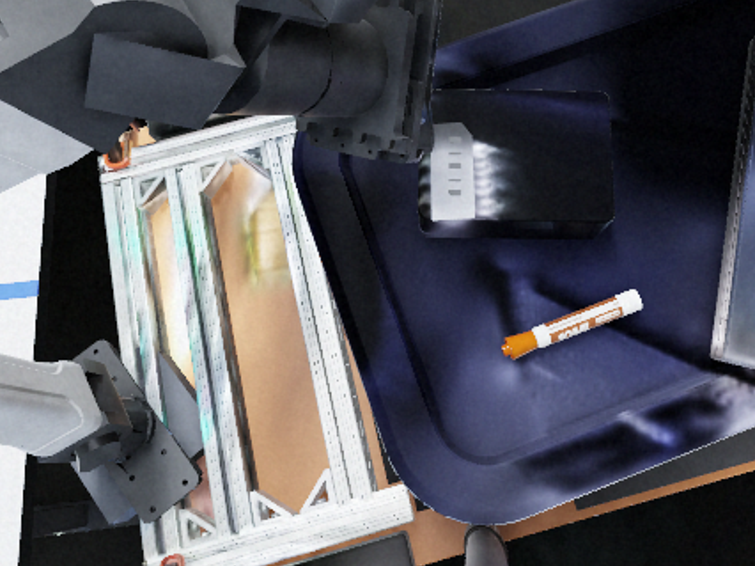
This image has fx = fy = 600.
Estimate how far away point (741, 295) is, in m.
0.47
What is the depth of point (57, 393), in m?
0.46
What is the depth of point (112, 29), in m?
0.20
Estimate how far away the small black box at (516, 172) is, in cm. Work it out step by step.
Actual size ≈ 12.2 cm
Edge pixels: (516, 90), (516, 239)
Size in pixels = 239 - 90 = 149 px
Depth = focal length × actual size / size in pixels = 600 × 12.2 / 149 = 49.1 cm
